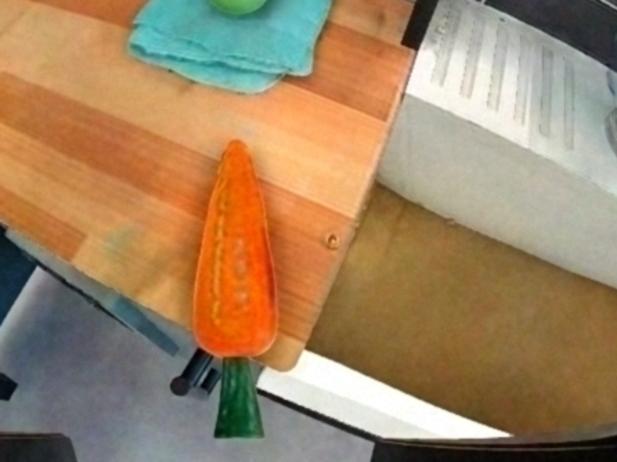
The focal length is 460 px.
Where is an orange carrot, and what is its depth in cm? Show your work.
Pixel: (233, 289)
Opposite edges: (195, 289), (276, 289)
Apparent size = 276 − 195 = 81 px
Real size ≈ 3.0 cm
Depth = focal length × real size ÷ apparent size = 460 × 3.0 ÷ 81 = 17.0 cm
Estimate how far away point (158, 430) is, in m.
0.614
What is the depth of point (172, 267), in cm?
19.2
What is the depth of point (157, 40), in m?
0.248
